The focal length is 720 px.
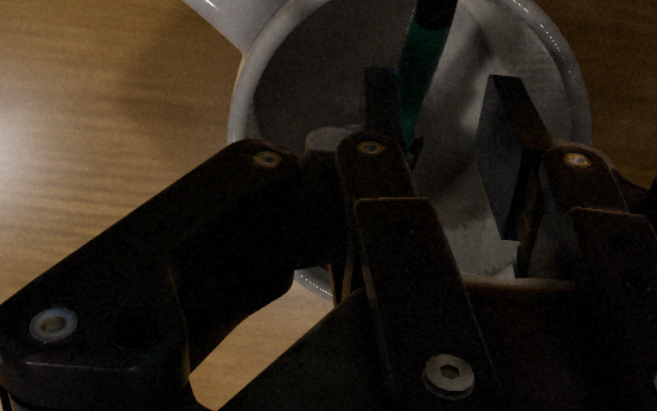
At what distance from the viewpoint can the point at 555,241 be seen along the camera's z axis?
114 millimetres

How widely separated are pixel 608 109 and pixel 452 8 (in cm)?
14.2

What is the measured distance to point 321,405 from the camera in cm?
8.1

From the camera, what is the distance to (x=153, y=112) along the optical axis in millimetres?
274

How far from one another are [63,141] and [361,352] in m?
0.22

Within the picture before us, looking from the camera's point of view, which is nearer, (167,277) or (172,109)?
(167,277)

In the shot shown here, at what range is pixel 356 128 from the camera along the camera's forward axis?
14.6cm

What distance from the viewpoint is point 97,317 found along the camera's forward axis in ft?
0.29

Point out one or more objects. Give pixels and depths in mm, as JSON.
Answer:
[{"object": "green pen", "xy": [422, 69], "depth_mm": 181}]

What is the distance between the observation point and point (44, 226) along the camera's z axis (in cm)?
28.6

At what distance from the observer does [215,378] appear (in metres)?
0.31

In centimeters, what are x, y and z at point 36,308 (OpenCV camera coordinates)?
(-3.5, 1.2, 8.8)

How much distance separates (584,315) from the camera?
0.320 ft

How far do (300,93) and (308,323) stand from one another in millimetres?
96

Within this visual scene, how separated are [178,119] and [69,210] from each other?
2.27 inches

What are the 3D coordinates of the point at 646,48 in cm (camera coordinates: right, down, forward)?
(12.0, -5.9, 27.1)
